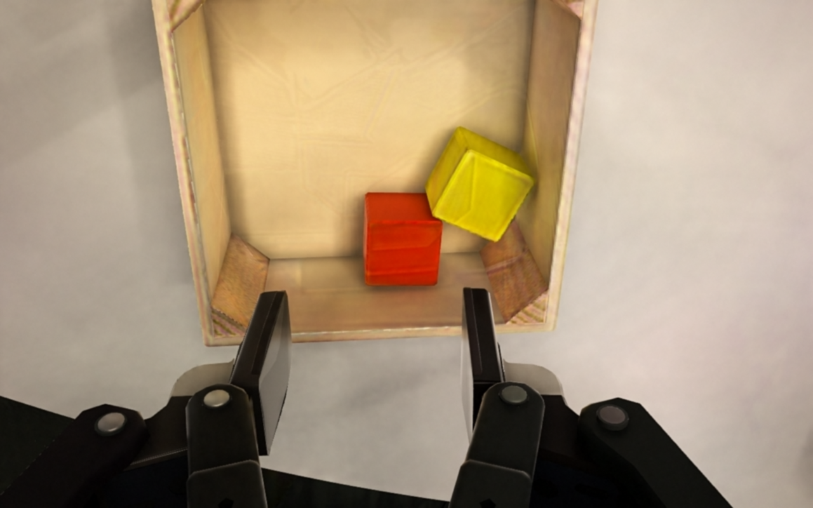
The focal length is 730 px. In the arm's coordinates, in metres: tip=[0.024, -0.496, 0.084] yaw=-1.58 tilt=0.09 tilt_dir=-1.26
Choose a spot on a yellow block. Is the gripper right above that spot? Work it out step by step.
Yellow block: pixel (472, 187)
Spot straight below the gripper: (361, 148)
Offset right in the picture: about 0.041 m
Offset up in the picture: about -0.007 m
Picture right, in the arm's axes = (cos(yaw), sin(yaw)) = (cos(-1.58), sin(-1.58)) = (-0.009, -1.000)
Picture up, in the arm's axes = (-sin(yaw), cos(yaw)) = (1.000, -0.009)
Move = offset right * picture right + offset up * picture up = 0.041 * (-0.009, -1.000) + (-0.007) * (1.000, -0.009) = (-0.007, -0.041) m
Target = tip + move = (0.024, -0.496) + (-0.007, -0.041) = (0.017, -0.537) m
Length of the move = sqrt((-0.007)^2 + (-0.041)^2) = 0.042 m
Lined up (within 0.02 m)? 0.042 >= 0.02, so no
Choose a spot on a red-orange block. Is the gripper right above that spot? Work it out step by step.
Red-orange block: pixel (404, 251)
Spot straight below the gripper: (361, 148)
Offset right in the picture: about 0.014 m
Offset up in the picture: about -0.033 m
Picture right, in the arm's axes = (cos(yaw), sin(yaw)) = (cos(-1.58), sin(-1.58)) = (-0.009, -1.000)
Picture up, in the arm's axes = (-sin(yaw), cos(yaw)) = (1.000, -0.009)
Move = offset right * picture right + offset up * picture up = 0.014 * (-0.009, -1.000) + (-0.033) * (1.000, -0.009) = (-0.033, -0.014) m
Target = tip + move = (0.024, -0.496) + (-0.033, -0.014) = (-0.009, -0.510) m
Length of the move = sqrt((-0.033)^2 + (-0.014)^2) = 0.036 m
Lined up (within 0.02 m)? 0.036 >= 0.02, so no
